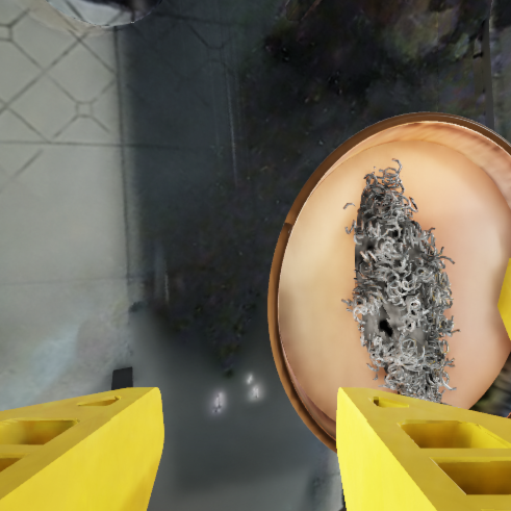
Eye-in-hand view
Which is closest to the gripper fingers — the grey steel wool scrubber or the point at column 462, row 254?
The grey steel wool scrubber
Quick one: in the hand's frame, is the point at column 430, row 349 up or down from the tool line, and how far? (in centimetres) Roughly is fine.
Down 2 cm
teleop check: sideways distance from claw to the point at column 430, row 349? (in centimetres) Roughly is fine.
Right 6 cm
